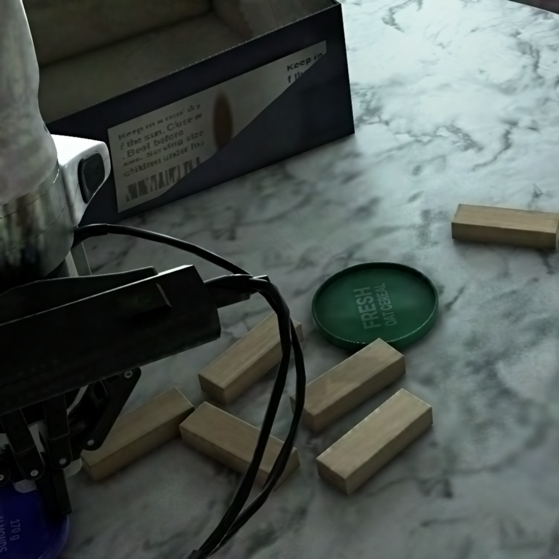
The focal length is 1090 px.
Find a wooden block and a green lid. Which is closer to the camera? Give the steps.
Wooden block: pixel (347, 476), depth ≈ 62.7 cm
Green lid: pixel (388, 311), depth ≈ 74.8 cm
Compare the depths: 62.7 < 74.8
Closer: wooden block
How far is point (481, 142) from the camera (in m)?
0.902
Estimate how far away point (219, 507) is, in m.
0.644
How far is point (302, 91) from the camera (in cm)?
89.5
